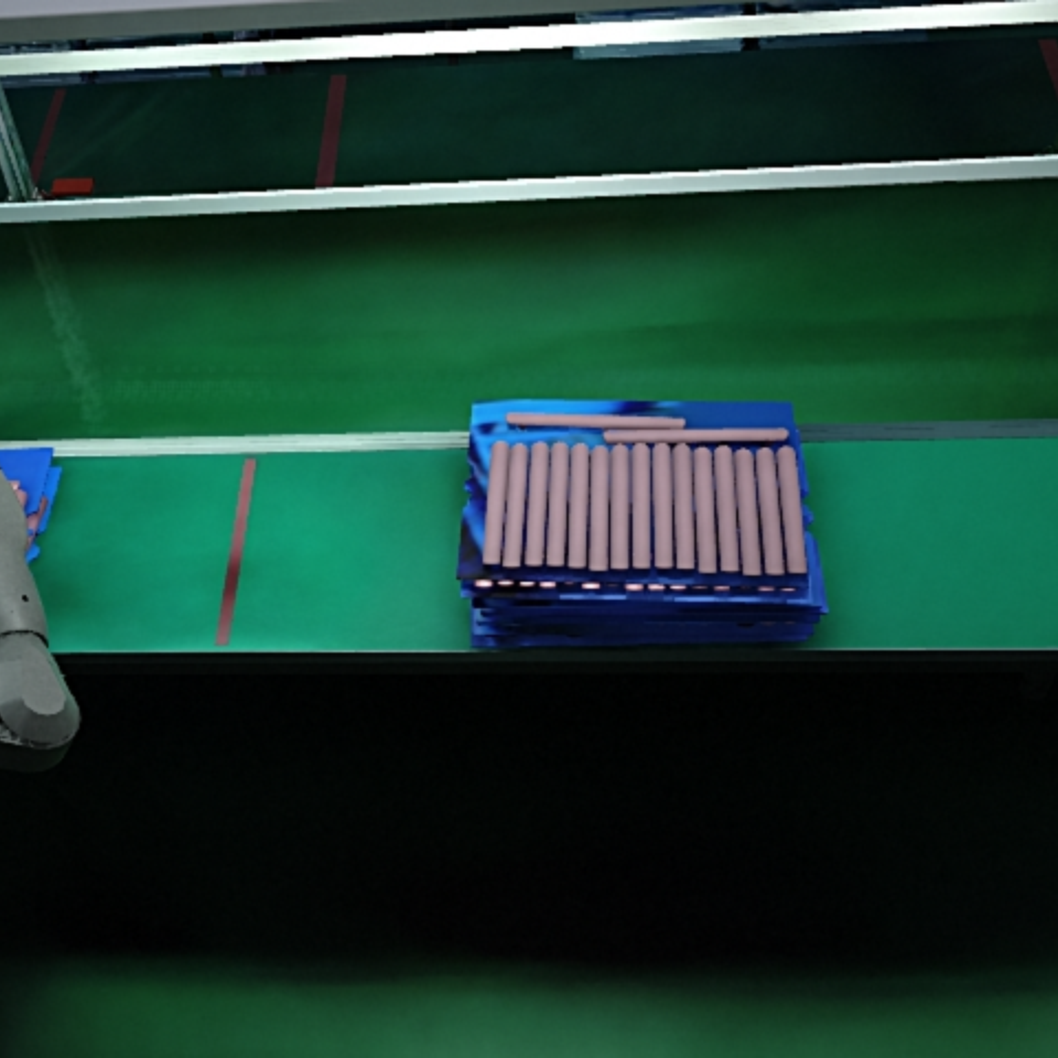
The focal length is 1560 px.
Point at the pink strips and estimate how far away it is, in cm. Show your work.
Location: (671, 470)
Edges: (487, 490), (799, 499)
Span in pixels = √((799 − 487)² + (499 − 490)²) = 312 px
Physical span ≈ 44.9 cm
Depth = focal length × physical span ÷ span in pixels = 1560 × 44.9 ÷ 312 = 224.5 cm
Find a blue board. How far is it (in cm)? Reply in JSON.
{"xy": [486, 422], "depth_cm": 243.8}
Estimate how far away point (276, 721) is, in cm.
317.9
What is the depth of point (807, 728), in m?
3.041
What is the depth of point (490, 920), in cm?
285.7
